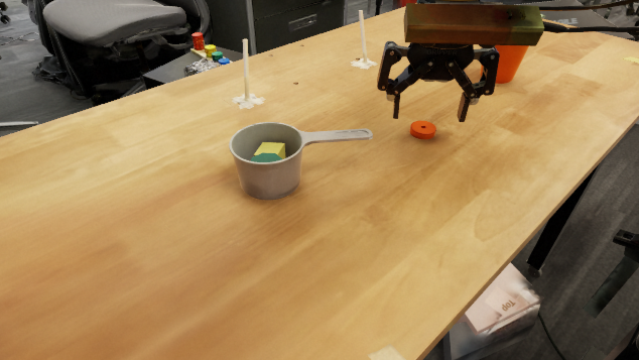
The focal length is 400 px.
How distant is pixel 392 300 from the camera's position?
368 millimetres

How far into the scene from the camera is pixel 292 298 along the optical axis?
1.210ft

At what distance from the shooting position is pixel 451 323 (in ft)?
1.166

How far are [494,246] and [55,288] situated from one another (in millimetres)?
435

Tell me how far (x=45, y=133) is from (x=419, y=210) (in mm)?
537

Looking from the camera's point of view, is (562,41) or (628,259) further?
(562,41)

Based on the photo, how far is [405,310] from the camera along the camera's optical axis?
1.182 feet

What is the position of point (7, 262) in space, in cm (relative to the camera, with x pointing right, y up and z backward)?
(-31.2, -8.3, -40.0)

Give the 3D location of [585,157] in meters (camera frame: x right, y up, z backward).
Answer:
(0.360, 0.030, -0.539)

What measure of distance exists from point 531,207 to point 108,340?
1.496 feet

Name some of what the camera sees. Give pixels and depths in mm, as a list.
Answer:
- white peg (245, 100): 652 mm
- grey cup (285, 172): 447 mm
- orange disc (417, 130): 570 mm
- yellow block (279, 147): 490 mm

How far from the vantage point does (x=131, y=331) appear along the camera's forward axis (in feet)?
1.128

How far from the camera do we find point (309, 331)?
344 millimetres

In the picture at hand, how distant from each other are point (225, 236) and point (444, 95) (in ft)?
1.471

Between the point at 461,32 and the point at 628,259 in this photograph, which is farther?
the point at 628,259

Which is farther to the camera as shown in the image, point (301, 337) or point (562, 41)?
point (562, 41)

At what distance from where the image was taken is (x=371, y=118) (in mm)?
616

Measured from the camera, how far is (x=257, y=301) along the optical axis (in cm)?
36.7
